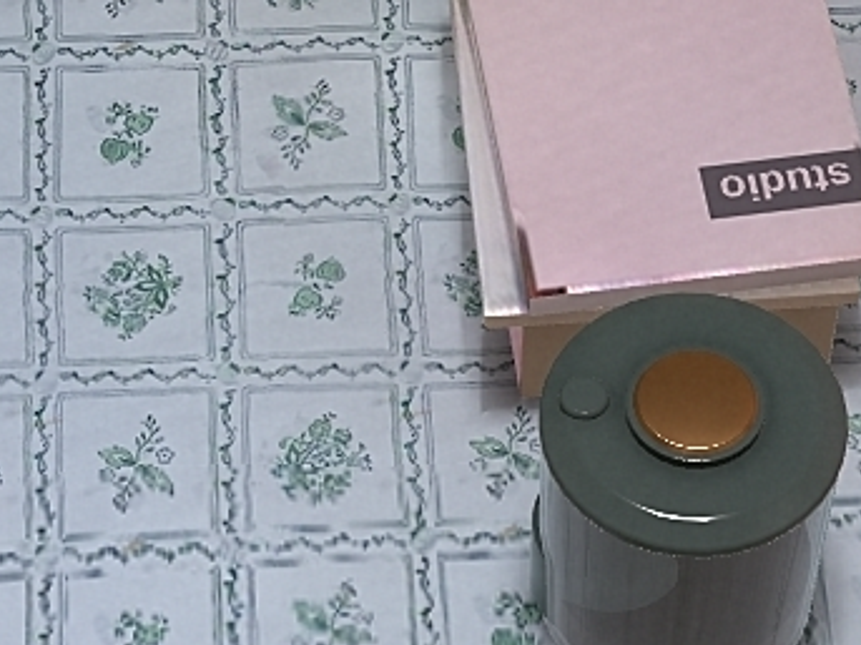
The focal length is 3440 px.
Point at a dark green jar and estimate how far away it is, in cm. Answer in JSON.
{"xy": [691, 420], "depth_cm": 143.4}
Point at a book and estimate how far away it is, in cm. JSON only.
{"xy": [488, 214], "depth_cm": 157.4}
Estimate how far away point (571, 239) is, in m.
1.55
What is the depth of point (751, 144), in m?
1.58
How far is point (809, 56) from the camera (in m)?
1.60
